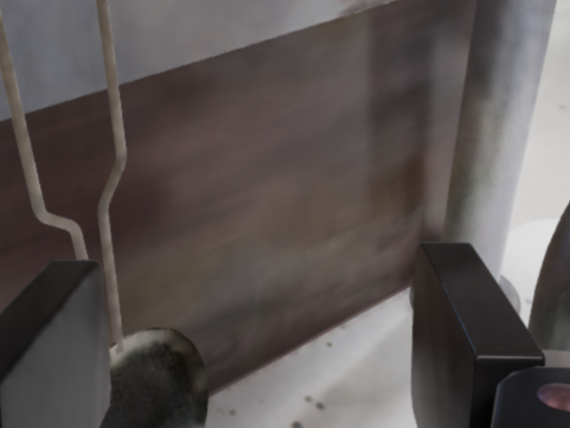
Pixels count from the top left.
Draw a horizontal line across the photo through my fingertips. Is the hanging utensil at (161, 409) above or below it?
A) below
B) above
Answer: A
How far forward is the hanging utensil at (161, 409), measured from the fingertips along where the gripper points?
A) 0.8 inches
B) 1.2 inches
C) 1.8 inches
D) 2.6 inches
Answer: D
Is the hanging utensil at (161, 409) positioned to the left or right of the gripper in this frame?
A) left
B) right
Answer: A
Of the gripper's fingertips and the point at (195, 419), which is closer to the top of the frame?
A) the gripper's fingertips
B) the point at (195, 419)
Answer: A
